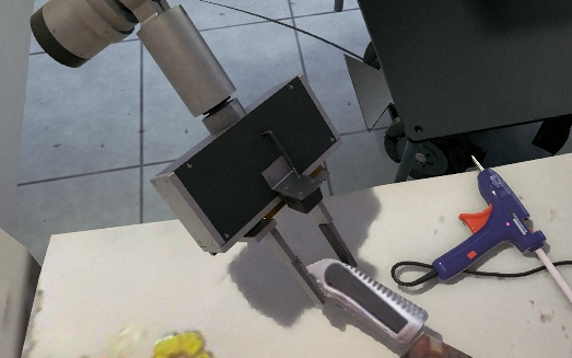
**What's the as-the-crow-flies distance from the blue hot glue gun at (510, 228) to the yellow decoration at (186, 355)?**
about 361 millimetres

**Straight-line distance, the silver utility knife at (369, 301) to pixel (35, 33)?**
about 367 millimetres

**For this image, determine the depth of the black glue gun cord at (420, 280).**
about 518 millimetres

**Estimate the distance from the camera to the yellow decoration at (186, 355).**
about 488 millimetres

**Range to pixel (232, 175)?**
about 412 millimetres

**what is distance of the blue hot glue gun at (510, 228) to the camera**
about 538 millimetres

